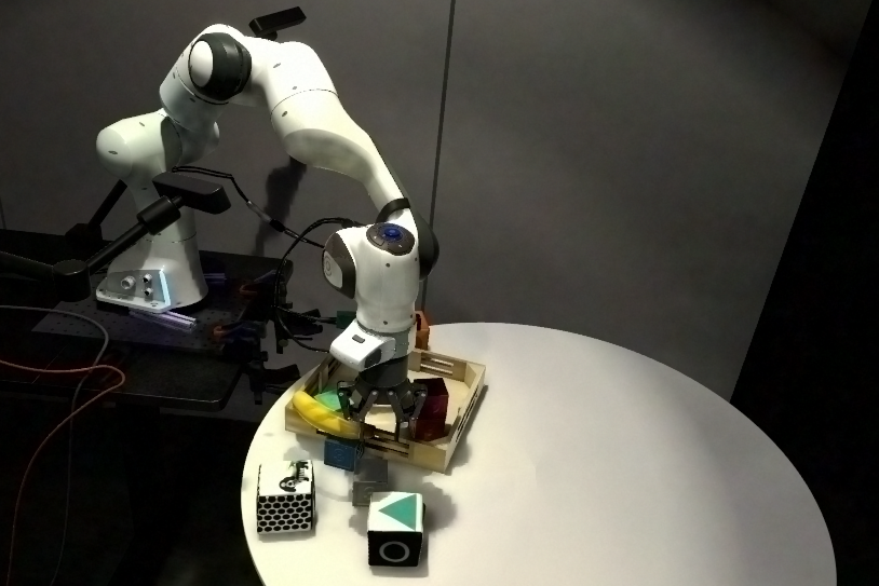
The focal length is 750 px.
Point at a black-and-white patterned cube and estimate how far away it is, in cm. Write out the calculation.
Location: (289, 509)
Edge pixels: (283, 461), (287, 532)
Size in pixels = √((287 − 283)² + (532 − 461)²) = 71 px
Physical size ≈ 10.7 cm
Depth = focal length × physical size / size in pixels = 750 × 10.7 / 71 = 113.0 cm
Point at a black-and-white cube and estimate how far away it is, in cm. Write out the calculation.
Location: (402, 515)
Edge pixels: (396, 492), (396, 566)
Size in pixels = 566 − 492 = 74 px
Physical size ≈ 10.5 cm
Depth = focal length × physical size / size in pixels = 750 × 10.5 / 74 = 106.4 cm
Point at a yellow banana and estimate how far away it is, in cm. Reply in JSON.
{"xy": [314, 410], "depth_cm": 125.7}
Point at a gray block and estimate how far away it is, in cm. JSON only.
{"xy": [364, 468], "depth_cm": 120.0}
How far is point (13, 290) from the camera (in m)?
1.62
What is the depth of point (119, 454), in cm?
228.0
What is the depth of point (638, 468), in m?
1.35
